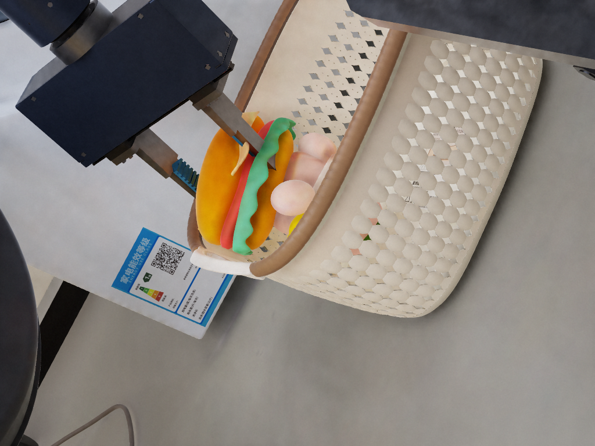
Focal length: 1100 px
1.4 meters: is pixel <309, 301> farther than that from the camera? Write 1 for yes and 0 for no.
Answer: 0
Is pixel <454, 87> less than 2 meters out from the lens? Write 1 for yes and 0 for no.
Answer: 1
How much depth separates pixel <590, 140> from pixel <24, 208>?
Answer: approx. 0.242 meters
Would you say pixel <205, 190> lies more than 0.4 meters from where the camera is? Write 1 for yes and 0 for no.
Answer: 1
